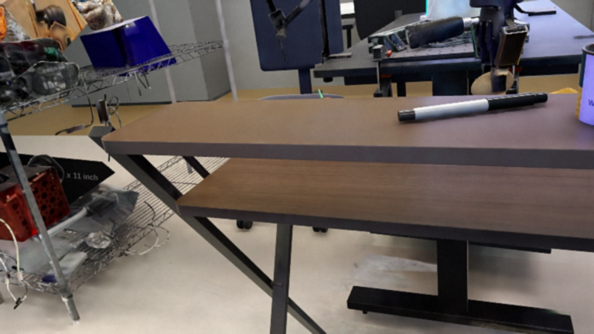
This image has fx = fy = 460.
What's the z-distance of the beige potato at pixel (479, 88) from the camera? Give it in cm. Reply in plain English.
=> Depth: 71.0 cm.
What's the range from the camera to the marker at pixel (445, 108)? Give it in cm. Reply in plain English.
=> I'd estimate 41.7 cm.
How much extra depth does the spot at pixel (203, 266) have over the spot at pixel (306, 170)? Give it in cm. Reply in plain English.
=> Estimated 109.3 cm.
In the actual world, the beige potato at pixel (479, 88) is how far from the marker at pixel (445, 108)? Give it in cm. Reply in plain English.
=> I get 33.5 cm.
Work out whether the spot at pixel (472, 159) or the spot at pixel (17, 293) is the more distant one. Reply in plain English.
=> The spot at pixel (17, 293) is deeper.
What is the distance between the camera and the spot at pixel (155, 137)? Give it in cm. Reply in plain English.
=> 47.9 cm from the camera.
